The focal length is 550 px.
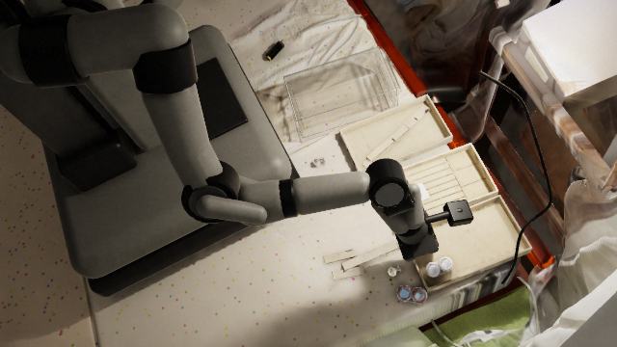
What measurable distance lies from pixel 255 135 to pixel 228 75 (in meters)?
0.177

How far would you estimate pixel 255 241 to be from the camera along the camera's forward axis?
48.15 inches

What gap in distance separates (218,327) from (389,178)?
52.4 centimetres

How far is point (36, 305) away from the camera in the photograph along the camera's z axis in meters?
1.245

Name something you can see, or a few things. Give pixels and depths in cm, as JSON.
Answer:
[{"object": "long beige divider", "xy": [412, 120], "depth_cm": 128.8}, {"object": "clear plastic case", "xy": [339, 104], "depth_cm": 126.2}, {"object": "beige plain tray", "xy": [366, 139], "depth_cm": 129.1}, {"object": "short beige divider", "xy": [342, 256], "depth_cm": 116.5}]

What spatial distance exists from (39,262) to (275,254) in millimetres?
567

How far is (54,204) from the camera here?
136.7 cm

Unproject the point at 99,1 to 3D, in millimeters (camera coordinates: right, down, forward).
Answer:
(-296, -244, 787)

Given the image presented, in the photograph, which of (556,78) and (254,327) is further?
(254,327)

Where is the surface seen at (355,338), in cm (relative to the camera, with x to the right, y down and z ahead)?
(9.2, 32.4, 108.5)

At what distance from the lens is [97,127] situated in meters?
1.040

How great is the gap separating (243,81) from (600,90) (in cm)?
69.4

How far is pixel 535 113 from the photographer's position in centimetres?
120.2

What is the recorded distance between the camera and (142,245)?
3.524 ft

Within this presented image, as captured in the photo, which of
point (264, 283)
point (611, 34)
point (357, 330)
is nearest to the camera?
point (611, 34)

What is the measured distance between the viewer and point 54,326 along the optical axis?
1.213 meters

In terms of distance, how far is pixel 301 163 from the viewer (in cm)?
129.9

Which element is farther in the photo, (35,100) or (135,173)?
(135,173)
